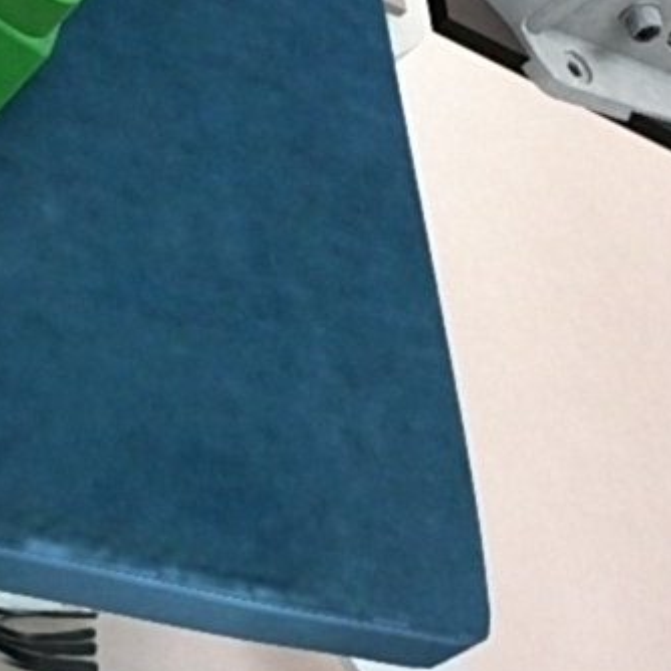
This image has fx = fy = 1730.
Pixel 107,449 lies at roughly 0.47 meters from the camera.
The range from the camera to pixel 187,358 is 0.50 meters.
The range from the camera to pixel 224,173 is 0.55 meters.
Between pixel 163,11 and pixel 83,459, the greater distance from the camera belongs to pixel 163,11.
Seen from the camera, pixel 280,547 lies at a depth of 0.49 meters.
